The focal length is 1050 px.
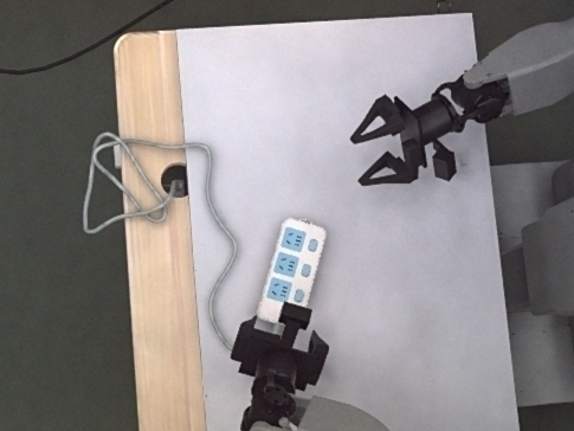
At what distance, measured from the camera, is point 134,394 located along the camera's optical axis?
2.286m

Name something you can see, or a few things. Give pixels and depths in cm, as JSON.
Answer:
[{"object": "white power strip", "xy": [292, 270], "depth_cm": 166.4}]

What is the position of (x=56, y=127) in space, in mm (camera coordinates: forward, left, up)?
(2366, 519, 198)

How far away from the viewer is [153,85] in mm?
1743

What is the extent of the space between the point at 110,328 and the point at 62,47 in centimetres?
64.9

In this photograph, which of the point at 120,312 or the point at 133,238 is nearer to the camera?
the point at 133,238

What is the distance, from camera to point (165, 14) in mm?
2439

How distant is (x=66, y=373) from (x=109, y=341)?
4.46 inches

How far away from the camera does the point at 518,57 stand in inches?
62.39

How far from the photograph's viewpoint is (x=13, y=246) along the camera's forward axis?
2311mm

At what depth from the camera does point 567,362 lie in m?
2.156

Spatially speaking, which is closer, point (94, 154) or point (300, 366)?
point (300, 366)

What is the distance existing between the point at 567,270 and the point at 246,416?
624 mm

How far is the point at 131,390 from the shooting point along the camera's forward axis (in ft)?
7.505

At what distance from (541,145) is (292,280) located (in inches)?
41.41

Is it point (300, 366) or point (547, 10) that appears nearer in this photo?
point (300, 366)

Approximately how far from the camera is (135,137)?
5.658 ft

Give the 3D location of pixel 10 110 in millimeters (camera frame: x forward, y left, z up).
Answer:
(2361, 622, 235)
